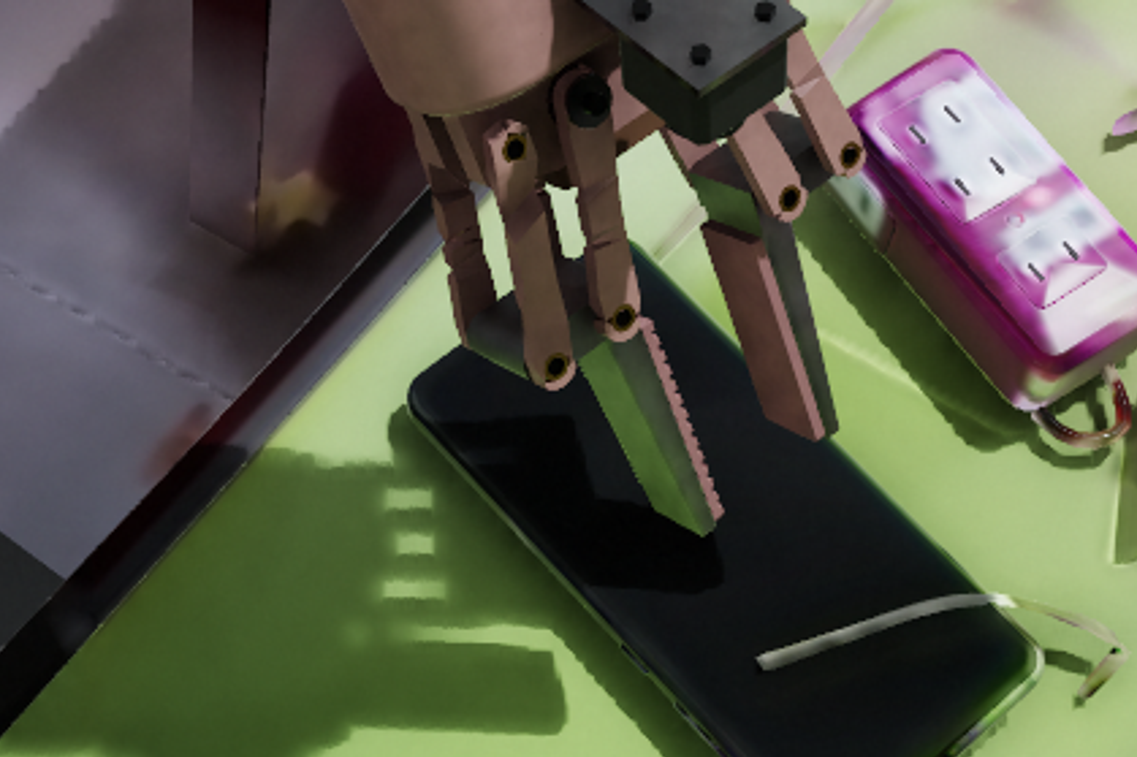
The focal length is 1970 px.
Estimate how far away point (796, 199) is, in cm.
42.7
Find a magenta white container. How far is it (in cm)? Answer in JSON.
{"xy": [978, 183], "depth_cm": 54.0}
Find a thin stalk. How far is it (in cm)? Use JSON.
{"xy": [885, 622], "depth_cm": 49.6}
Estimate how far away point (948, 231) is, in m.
0.533
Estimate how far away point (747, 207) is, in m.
0.429
